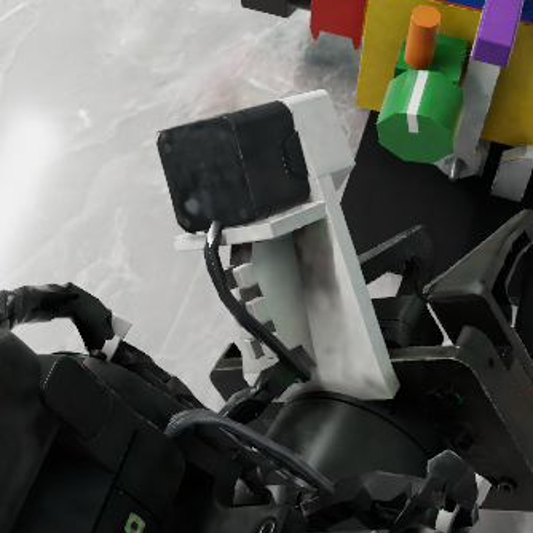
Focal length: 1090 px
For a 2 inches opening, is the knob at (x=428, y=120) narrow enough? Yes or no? yes
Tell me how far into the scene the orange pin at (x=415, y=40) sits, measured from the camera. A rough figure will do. 18 inches
